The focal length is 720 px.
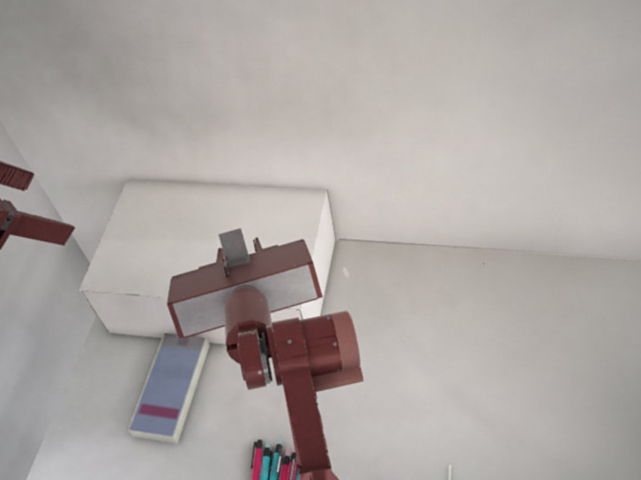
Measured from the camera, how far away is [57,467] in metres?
1.008

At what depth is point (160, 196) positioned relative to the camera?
112.8 centimetres

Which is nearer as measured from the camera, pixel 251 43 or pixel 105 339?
pixel 251 43

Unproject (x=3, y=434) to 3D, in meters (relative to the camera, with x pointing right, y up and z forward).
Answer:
(-0.509, -0.313, 1.161)

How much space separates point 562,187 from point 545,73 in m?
0.205

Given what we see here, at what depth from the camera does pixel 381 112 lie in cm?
95.2

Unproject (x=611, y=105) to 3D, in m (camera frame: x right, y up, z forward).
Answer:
(0.352, 0.163, 0.880)

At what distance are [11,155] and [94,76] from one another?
0.801 ft

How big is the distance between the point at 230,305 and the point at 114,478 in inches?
16.53

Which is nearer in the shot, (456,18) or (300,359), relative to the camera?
(300,359)

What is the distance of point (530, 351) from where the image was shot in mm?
1030

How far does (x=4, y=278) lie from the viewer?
1136 millimetres

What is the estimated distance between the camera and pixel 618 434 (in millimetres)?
945

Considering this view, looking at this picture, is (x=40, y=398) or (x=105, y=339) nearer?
(x=105, y=339)

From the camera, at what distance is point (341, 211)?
1.134 meters

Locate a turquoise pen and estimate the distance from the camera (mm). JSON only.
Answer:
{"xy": [266, 454], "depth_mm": 974}

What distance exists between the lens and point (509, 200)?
3.436 ft

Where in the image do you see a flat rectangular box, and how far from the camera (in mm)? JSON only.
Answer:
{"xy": [164, 421], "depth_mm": 1007}

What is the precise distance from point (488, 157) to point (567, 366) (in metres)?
0.311
